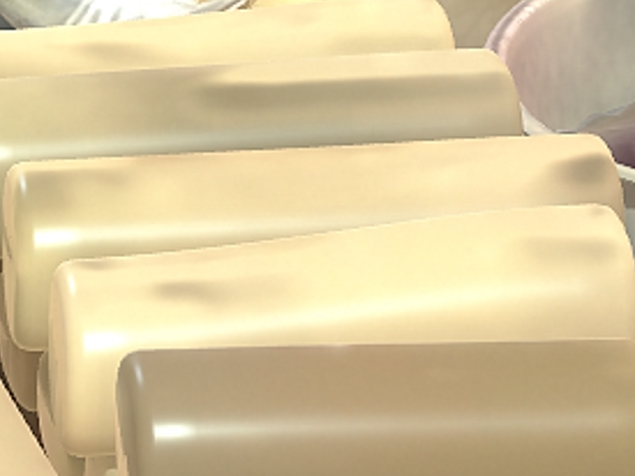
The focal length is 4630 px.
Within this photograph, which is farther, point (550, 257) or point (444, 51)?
point (444, 51)

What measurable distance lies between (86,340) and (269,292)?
0.050m

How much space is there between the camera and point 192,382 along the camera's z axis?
1146 millimetres

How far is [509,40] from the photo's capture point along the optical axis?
147.5cm

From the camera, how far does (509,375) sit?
115.9cm

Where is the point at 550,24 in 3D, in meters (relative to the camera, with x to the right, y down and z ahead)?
(0.076, -0.069, 1.507)

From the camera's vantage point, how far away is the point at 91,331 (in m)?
1.193

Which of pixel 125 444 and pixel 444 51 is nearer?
pixel 125 444

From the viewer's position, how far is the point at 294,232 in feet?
4.108

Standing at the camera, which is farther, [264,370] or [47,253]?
[47,253]

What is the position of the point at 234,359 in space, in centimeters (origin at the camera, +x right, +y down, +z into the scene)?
(-2.1, 3.0, 115.7)

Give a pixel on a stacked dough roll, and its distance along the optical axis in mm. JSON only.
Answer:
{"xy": [269, 454], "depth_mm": 1140}

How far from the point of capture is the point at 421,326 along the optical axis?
1207mm

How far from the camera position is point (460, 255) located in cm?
121.7

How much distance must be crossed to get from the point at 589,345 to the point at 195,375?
10.4 cm

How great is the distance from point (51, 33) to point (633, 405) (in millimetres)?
279

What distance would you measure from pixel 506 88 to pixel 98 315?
7.20 inches

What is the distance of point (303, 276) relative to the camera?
1.210m
